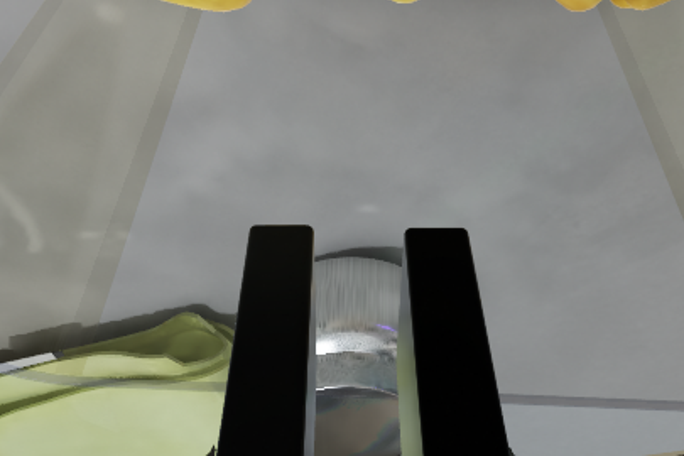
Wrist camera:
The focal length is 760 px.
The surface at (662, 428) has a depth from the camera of 41 centimeters.
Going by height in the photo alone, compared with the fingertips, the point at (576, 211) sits higher.
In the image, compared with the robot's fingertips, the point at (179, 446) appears lower.
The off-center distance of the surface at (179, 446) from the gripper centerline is 8 centimeters to the left.
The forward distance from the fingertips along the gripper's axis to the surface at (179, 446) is 17 centimeters.
